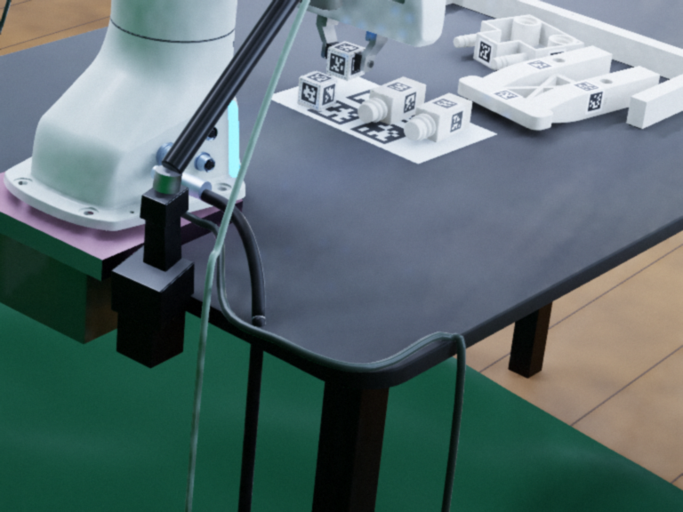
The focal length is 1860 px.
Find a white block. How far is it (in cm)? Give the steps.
Location: (391, 103)
Edge pixels: (385, 83), (400, 120)
Size in pixels = sqrt((400 - 385)^2 + (120 - 83)^2) = 40 px
Actual size: about 4.3 cm
Depth = focal length * actual size / size in pixels = 1860 * 4.3 / 40 = 199.9 cm
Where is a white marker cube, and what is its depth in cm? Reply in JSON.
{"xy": [340, 65], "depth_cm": 195.4}
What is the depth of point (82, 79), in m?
1.63
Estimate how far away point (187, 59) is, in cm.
160.8
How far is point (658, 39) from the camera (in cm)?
223.3
